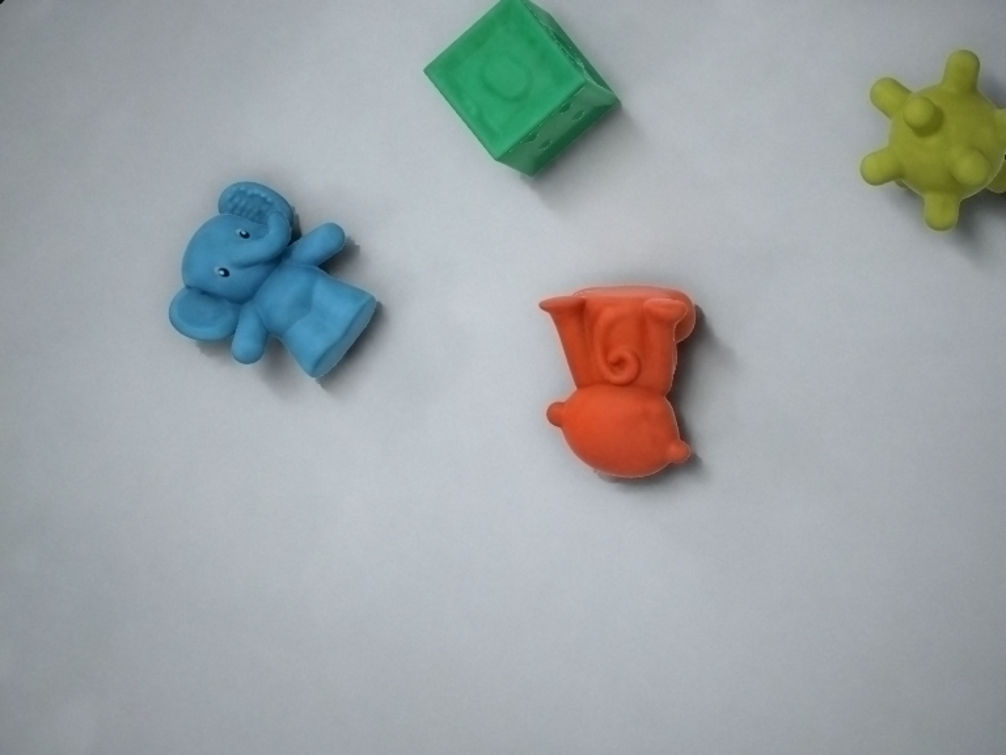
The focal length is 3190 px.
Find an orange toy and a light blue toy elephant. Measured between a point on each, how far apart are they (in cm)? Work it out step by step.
Orange toy: pixel (632, 374), depth ≈ 137.2 cm
Light blue toy elephant: pixel (227, 262), depth ≈ 143.4 cm
Offset across the image ≈ 18.7 cm
Depth offset = 143.4 - 137.2 = 6.2 cm
Straight-line distance = sqrt(offset across the image^2 + depth offset^2) = sqrt(18.7^2 + 6.2^2) = 19.7 cm
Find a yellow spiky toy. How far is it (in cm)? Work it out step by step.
Location: (937, 138)
Opposite edges: (865, 180), (998, 108)
Apparent span = sqrt((998 - 865)^2 + (180 - 108)^2) = 151 px
Real span ≈ 6.3 cm
Depth = focal length * real span / apparent span = 3190 * 6.3 / 151 = 133.1 cm
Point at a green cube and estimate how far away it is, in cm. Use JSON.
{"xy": [520, 74], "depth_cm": 138.2}
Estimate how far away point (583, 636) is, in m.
1.408
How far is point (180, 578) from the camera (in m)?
1.470
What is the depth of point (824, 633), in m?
1.375
